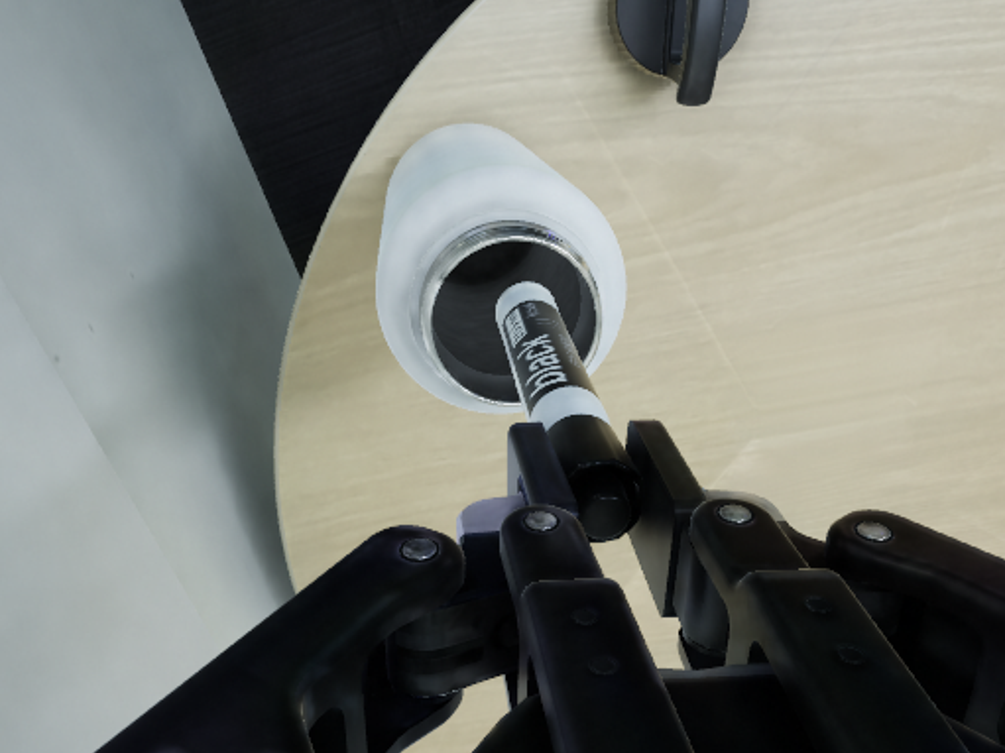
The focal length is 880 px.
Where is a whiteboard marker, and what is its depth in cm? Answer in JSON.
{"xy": [535, 366], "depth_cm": 20.5}
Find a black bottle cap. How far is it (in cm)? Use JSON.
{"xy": [689, 20], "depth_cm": 40.8}
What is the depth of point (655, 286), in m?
0.521
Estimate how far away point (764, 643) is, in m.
0.103
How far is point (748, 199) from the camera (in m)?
0.505
